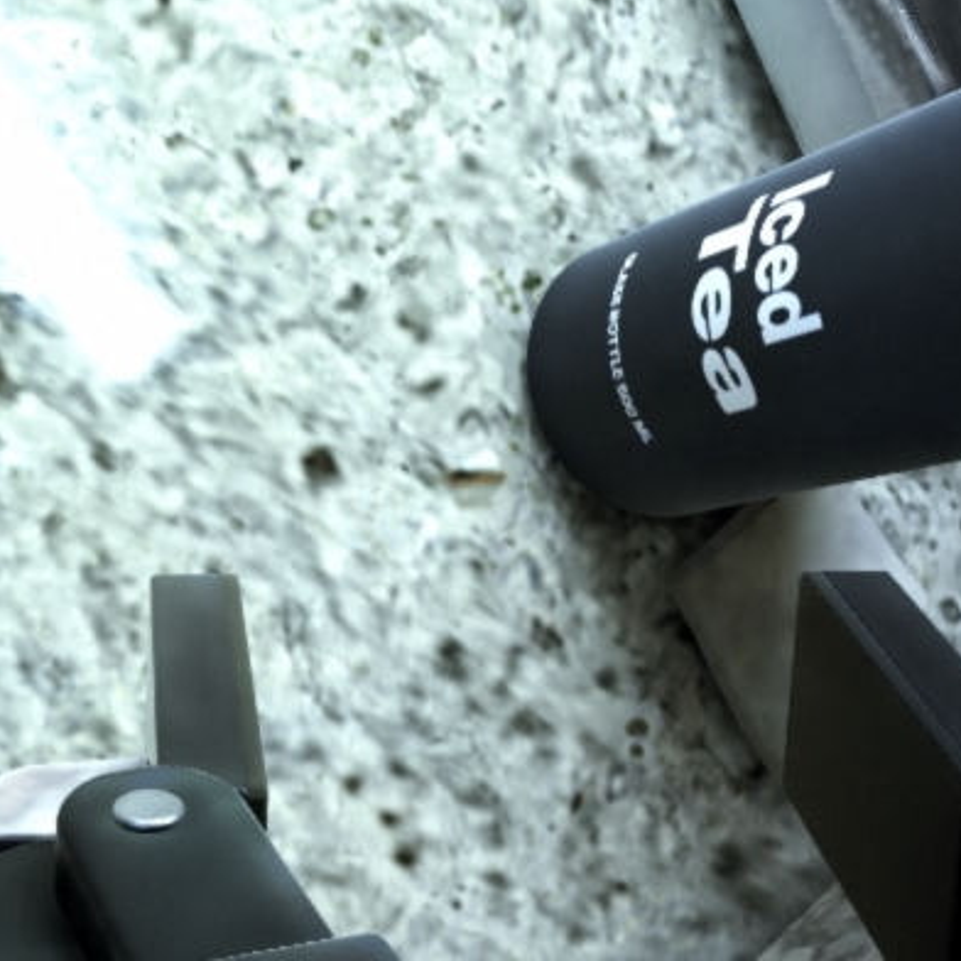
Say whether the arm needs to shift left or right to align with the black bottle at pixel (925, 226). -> right
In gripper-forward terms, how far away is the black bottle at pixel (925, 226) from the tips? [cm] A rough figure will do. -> 19 cm
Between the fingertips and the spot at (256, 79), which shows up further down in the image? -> the fingertips
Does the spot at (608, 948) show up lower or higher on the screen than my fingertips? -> lower
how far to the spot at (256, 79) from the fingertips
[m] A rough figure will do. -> 0.32 m
